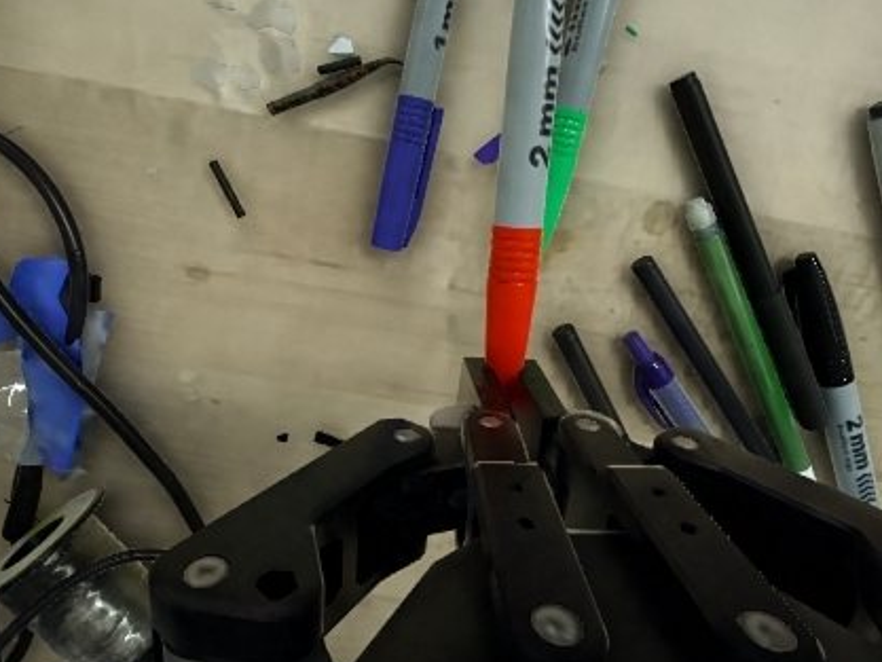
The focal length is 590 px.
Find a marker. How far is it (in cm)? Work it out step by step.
Location: (529, 47)
Opposite edges: (512, 22), (562, 27)
Size in the image = √((562 - 512)² + (27 - 22)²) = 50 px
Physical size ≈ 1.2 cm
Distance from the camera = focal length · physical size / size in the image = 590 · 1.2 / 50 = 14.2 cm
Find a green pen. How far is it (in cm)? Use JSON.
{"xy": [781, 432], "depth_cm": 22.1}
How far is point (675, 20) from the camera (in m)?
0.185
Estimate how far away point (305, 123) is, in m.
0.193
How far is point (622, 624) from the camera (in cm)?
7.6
